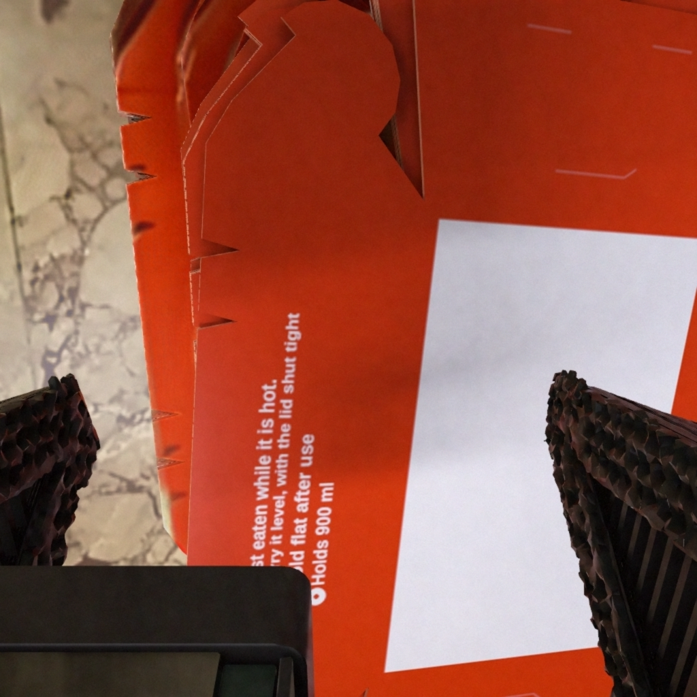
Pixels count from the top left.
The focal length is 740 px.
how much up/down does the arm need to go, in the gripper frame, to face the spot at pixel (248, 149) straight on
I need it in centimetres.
Up by 3.0 centimetres.
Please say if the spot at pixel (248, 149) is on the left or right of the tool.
Left.
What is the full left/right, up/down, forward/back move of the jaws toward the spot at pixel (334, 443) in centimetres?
Right by 0.1 centimetres; down by 6.1 centimetres; forward by 7.4 centimetres.
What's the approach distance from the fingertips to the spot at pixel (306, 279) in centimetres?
8.4 centimetres.
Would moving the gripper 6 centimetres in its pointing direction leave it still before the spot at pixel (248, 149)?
Yep.
